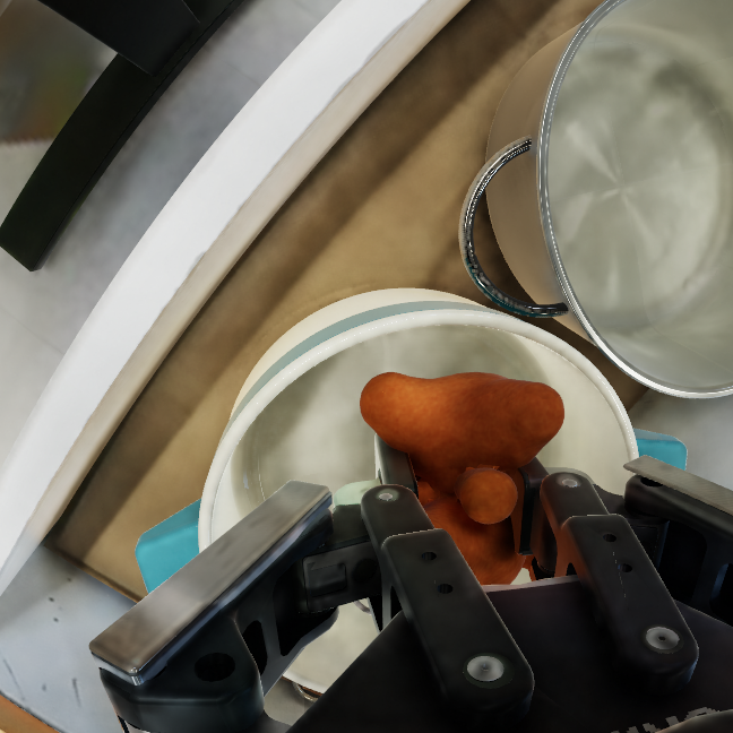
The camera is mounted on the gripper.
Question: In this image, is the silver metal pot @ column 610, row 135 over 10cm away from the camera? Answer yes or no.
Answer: Yes

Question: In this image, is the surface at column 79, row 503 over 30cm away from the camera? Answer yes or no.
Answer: No

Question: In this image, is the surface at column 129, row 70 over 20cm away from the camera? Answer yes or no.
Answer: Yes

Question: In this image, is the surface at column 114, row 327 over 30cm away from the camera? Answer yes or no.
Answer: No

